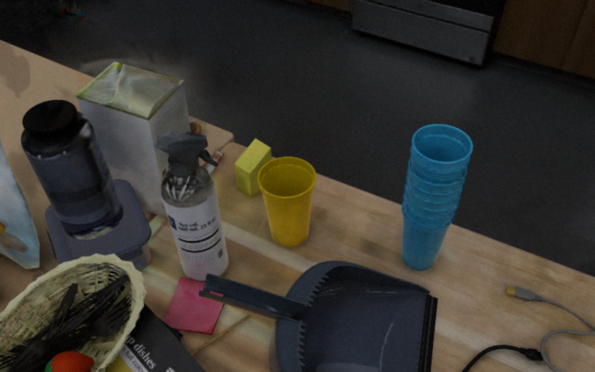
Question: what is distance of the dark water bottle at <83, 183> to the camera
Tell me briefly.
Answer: Looks like 74.3 cm.

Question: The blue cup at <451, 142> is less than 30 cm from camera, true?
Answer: no

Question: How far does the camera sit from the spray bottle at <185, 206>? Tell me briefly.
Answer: Close to 71.5 cm.

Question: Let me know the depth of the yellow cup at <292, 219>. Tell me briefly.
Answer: Close to 83.2 cm.

